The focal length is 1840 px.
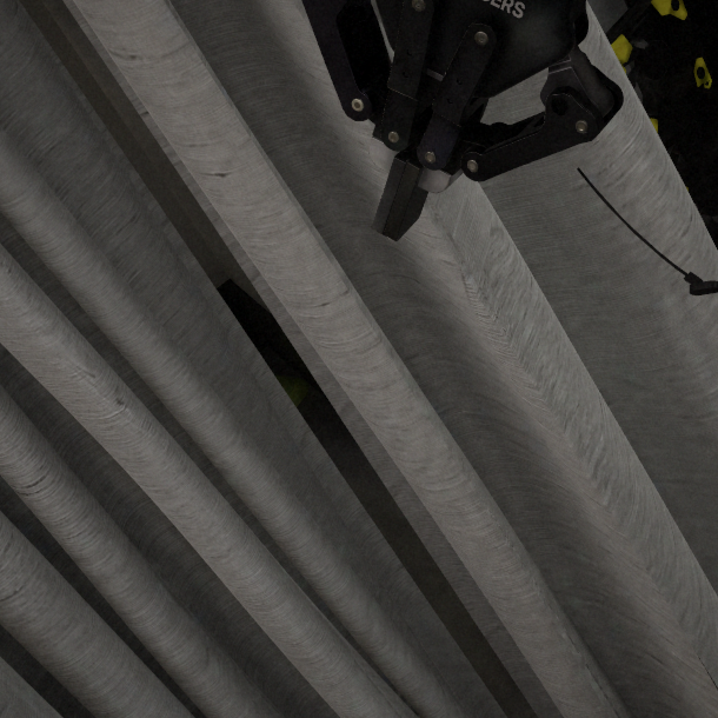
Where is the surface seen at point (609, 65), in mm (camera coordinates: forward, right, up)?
(1108, 151, 177)

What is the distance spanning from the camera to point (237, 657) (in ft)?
4.184

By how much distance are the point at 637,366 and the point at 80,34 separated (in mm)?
1476

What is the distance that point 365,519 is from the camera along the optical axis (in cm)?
139.1

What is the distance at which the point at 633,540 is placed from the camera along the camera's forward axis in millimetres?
1113

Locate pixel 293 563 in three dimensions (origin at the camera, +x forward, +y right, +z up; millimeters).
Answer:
(1155, -41, -128)

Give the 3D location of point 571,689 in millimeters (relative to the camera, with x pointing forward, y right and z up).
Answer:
(1200, 139, -215)

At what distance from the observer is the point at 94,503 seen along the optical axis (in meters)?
1.075

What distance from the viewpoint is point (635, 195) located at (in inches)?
45.55

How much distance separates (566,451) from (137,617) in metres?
0.280

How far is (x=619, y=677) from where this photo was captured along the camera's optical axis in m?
1.321

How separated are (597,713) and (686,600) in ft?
0.346

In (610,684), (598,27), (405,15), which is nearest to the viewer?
(405,15)

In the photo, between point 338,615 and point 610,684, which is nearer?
point 338,615

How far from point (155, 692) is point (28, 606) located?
0.121 m

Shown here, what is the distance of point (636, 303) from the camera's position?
121.3 cm

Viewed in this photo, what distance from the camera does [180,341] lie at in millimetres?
1130

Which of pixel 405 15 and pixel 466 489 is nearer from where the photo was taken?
pixel 405 15

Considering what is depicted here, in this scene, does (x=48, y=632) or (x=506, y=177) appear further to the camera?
(x=506, y=177)

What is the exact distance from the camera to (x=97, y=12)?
838 millimetres

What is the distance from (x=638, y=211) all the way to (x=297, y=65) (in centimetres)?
32.4

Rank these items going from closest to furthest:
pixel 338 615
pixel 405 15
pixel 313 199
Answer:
pixel 405 15, pixel 313 199, pixel 338 615

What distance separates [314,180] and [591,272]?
257 millimetres
